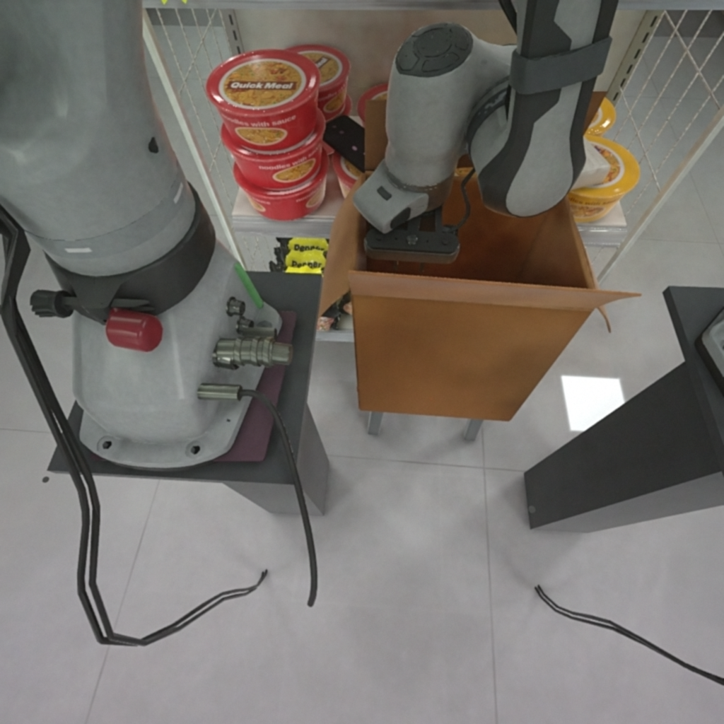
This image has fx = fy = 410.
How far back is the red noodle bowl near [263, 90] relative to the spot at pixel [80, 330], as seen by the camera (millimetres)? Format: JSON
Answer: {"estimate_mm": 270}
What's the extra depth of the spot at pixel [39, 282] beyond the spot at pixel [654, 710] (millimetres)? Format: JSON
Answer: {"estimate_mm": 500}
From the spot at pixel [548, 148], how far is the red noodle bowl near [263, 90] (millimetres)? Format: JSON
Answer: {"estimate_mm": 426}
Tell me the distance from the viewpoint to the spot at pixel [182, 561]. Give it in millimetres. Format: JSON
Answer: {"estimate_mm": 950}
